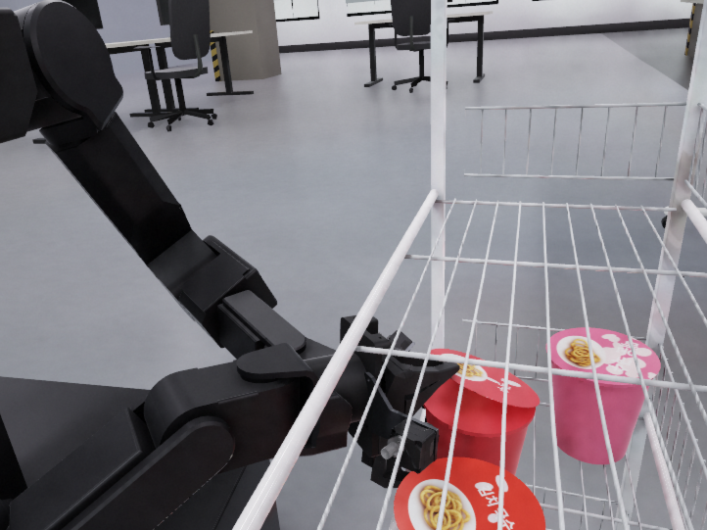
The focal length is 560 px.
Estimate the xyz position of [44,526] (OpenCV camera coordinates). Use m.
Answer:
(-0.195, 0.165, 0.346)

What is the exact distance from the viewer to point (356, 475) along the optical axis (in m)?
1.052

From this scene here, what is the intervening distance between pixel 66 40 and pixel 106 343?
1139mm

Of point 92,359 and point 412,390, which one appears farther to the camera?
point 92,359

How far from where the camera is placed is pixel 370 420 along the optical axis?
0.443 m

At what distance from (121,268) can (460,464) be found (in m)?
1.824

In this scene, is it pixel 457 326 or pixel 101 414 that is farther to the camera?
pixel 457 326

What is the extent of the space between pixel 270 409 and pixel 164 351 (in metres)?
1.175

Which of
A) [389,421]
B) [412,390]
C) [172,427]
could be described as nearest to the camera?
[172,427]

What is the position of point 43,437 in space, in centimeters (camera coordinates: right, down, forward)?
(-46.0, 25.5, 81.0)

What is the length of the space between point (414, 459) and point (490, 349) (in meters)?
1.082

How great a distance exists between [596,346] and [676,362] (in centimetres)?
86.1

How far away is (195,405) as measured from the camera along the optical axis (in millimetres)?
378

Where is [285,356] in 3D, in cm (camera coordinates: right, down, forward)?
(-5.4, 7.1, 43.5)

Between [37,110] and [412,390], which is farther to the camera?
[37,110]

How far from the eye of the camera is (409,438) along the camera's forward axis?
0.378 meters

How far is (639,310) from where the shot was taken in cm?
155.3

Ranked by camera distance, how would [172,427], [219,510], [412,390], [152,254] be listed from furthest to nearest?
[152,254], [219,510], [412,390], [172,427]

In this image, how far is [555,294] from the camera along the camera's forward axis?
166.0 centimetres

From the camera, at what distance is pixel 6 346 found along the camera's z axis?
1.552m

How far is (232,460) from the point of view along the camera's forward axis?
1.316 ft

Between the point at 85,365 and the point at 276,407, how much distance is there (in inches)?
48.33

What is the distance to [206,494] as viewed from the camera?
2.293 ft
